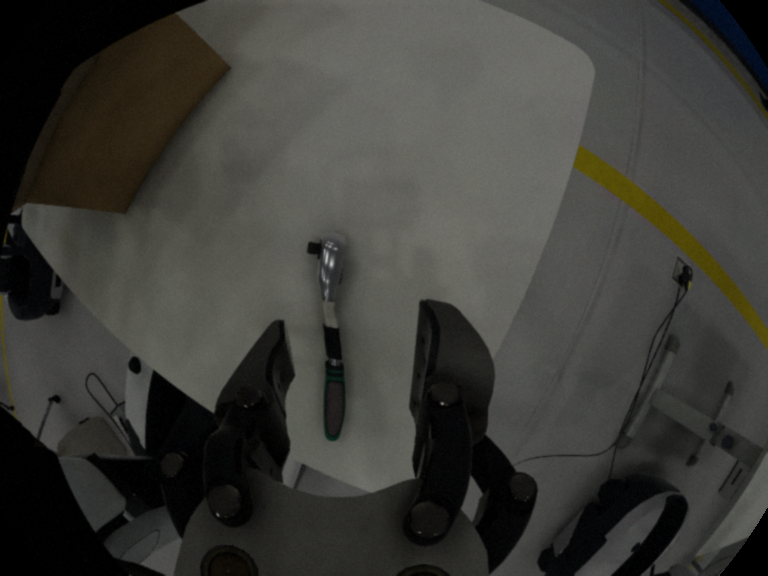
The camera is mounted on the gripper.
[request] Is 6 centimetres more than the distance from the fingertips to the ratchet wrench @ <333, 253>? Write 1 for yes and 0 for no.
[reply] 0
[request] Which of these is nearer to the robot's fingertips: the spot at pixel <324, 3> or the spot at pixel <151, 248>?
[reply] The spot at pixel <151, 248>.
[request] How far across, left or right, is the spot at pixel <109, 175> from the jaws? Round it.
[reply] Left 30 centimetres.
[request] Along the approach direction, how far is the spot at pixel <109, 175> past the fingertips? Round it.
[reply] 17 centimetres.
